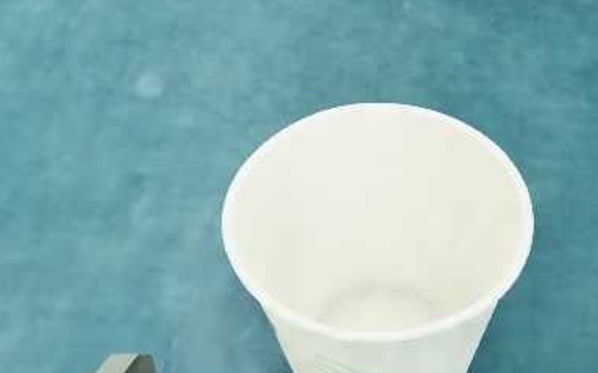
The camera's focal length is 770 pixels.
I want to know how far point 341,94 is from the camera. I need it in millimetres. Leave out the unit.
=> 336
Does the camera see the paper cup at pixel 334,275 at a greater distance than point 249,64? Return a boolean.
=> False
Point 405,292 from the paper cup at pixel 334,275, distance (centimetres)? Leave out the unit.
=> 2.7
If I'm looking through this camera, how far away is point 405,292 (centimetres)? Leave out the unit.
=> 26.3
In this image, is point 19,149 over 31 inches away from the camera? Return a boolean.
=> False
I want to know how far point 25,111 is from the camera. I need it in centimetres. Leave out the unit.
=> 34.6
